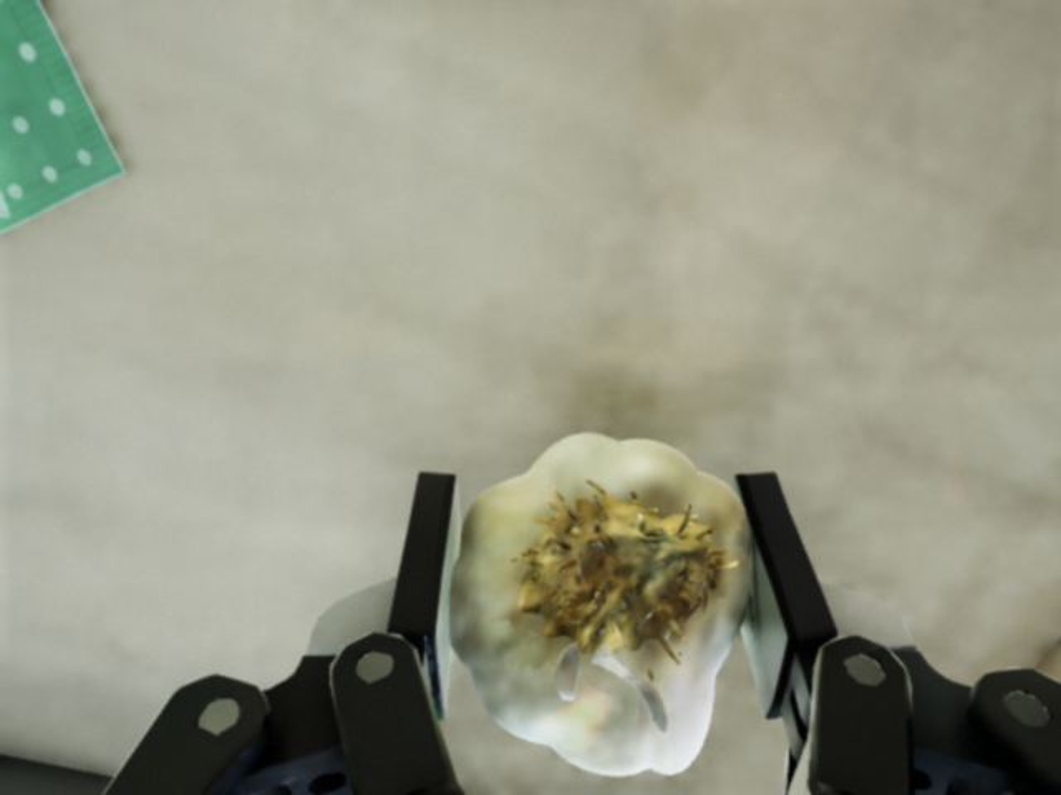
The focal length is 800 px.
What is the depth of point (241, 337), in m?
0.166
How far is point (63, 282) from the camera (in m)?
0.161
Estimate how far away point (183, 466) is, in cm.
18.2
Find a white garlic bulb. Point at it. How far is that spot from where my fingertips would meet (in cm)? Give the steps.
Where the fingertips would meet: at (592, 498), depth ≈ 15.1 cm
White garlic bulb: at (569, 593), depth ≈ 11.5 cm
Forward = object depth − fingertip depth = 11.5 − 15.1 = -3.6 cm
Right of the fingertips ≈ -0.6 cm
Down from the fingertips ≈ 0.9 cm
Distance = √(forward² + right² + down²) = √((-3.6)² + (-0.6)² + 0.9²) = 3.8 cm
